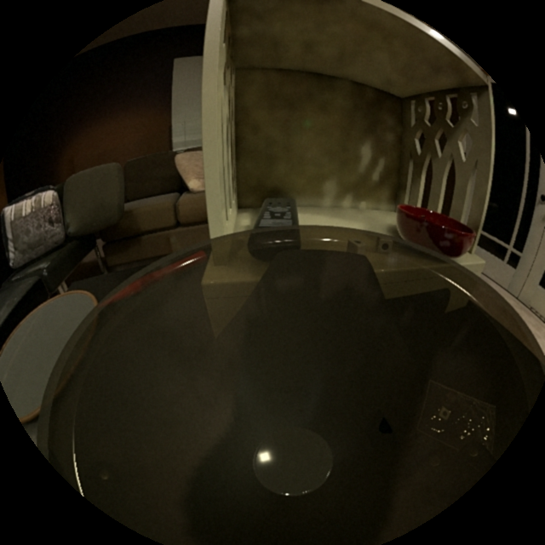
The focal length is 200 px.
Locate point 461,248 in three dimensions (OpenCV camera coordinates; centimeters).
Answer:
(22.6, -2.9, 16.6)

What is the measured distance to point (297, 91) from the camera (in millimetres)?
271

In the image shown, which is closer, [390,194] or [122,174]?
[390,194]

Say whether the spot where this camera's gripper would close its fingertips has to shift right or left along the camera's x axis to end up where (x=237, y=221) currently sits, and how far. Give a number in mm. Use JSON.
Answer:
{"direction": "left", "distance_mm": 63}

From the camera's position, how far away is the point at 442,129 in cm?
20.9

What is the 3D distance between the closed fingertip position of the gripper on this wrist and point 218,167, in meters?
0.166

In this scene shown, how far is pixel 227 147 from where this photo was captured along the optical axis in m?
0.210

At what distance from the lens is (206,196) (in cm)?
14.6

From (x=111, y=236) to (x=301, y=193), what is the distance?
4.650 feet

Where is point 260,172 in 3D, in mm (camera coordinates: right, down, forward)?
(-23, -189, 350)

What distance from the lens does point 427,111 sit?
0.225m

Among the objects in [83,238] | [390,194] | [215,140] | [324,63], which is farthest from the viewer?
[83,238]

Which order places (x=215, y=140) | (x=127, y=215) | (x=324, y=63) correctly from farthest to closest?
(x=127, y=215)
(x=324, y=63)
(x=215, y=140)

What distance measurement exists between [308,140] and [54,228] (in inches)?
51.86

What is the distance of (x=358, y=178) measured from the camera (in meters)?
0.372

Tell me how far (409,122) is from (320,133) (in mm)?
220

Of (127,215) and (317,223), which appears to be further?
(127,215)

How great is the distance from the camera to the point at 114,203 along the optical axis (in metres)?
0.857

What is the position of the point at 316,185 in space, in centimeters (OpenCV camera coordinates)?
(8.8, -17.5, 37.4)

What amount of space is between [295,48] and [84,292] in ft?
1.824

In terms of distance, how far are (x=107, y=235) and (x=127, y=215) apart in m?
0.224

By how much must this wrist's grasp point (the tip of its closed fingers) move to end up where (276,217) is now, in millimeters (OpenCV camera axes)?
(-4, -136, 153)

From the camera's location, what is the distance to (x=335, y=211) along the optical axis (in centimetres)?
37.0

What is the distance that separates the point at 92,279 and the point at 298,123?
1.775 feet

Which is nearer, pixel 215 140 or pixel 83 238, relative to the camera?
pixel 215 140

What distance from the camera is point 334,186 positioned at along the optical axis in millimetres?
379
